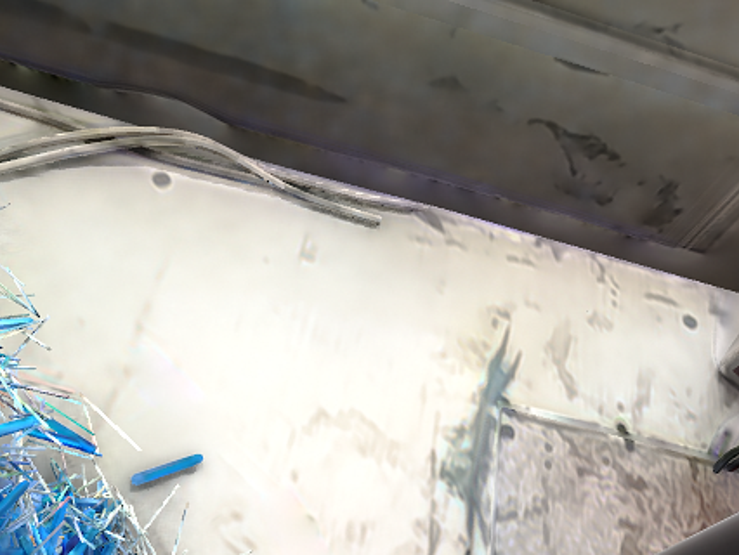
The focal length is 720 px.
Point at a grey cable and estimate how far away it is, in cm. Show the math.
Location: (212, 170)
Opposite edges: (126, 148), (273, 186)
Apparent span = √((273 − 126)² + (186 − 148)²) = 152 px
Physical span ≈ 9.7 cm
Distance = focal length × physical span / apparent span = 720 × 9.7 / 152 = 45.9 cm
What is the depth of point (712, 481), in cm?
46.0
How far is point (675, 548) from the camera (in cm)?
31.6
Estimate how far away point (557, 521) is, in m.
0.416
